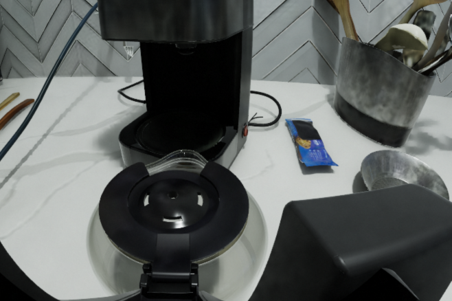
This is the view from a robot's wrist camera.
1. Which way is the utensil holder at (374, 98) from the fingertips, left or right, and how far, in millimeters?
right: 300
2. If I want the jaws centered on the black coffee maker at (189, 6) vertically in the wrist view, how far up or down do I go, in millimeters?
up: 156
3. Is the target, the blue packet at (318, 155), left or right of where the fingers are?
right
4. Would you say the end effector should go up or down, in its camera view, to point directly at the utensil holder at (374, 98)?
up
5. With 280 millimetres more along my pointing direction, would I still be short of the black coffee maker at (189, 6)? (Y/N)
N
6. Going 140 millimetres along the direction the fingers point: short of the utensil holder at (374, 98) still? (Y/N)
Y
7. Along the gripper's pointing direction, how far is the fingertip plane from the blue packet at (318, 155), in millimeters?
218
